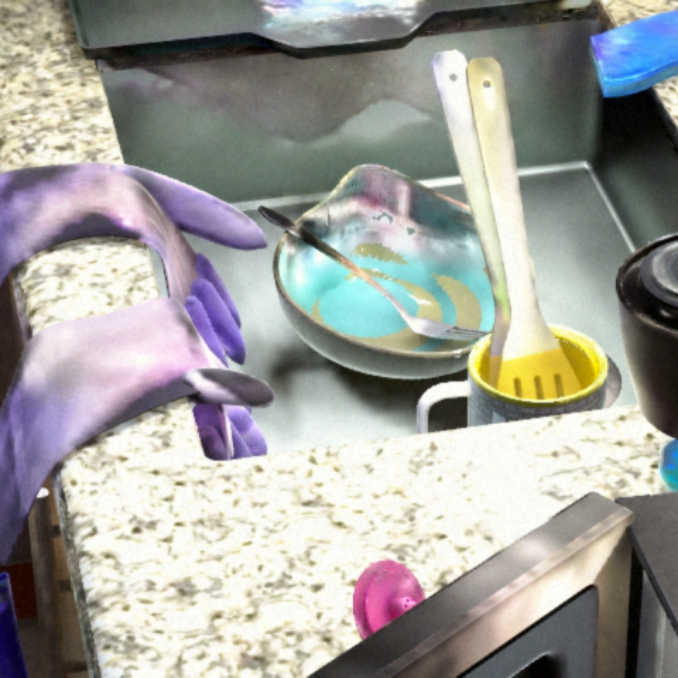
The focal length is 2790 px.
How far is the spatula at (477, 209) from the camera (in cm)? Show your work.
Actual size ≈ 20.2 cm
Opposite edges: (446, 51), (504, 341)
Size in the image = √((504 − 446)² + (341 − 51)²) = 296 px
Distance from the camera = focal length × actual size ÷ size in the image = 2790 × 20.2 ÷ 296 = 190.4 cm
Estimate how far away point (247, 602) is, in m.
1.520
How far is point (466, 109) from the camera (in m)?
1.866
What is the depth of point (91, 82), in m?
1.991
